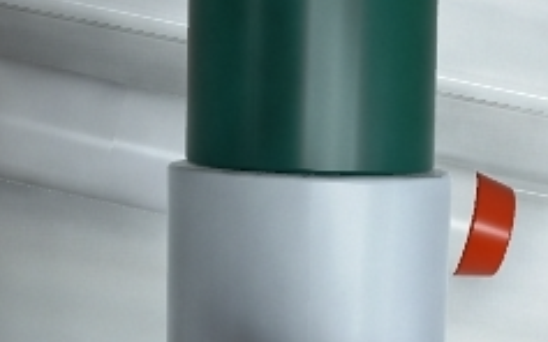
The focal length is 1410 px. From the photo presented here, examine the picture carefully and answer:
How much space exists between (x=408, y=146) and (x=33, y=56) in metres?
0.148

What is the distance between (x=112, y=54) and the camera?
0.747ft

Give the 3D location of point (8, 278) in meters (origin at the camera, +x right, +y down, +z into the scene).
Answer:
(-0.041, 0.017, 0.221)

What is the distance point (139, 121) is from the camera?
0.711 feet

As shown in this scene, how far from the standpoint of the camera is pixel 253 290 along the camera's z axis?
89 mm

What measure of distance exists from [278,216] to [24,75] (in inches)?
5.36

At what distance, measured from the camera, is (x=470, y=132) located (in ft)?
0.762

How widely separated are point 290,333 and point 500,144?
0.495 feet

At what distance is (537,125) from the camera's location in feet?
0.749

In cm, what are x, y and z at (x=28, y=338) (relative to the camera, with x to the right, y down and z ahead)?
(-3.7, 2.6, 21.6)

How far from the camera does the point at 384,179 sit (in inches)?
3.50

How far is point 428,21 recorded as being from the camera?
0.304 feet

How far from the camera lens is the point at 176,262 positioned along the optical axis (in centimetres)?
9.4

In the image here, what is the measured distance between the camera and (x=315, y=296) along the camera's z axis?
8.8 cm

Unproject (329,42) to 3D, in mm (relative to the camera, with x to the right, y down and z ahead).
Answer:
(3, -8, 88)
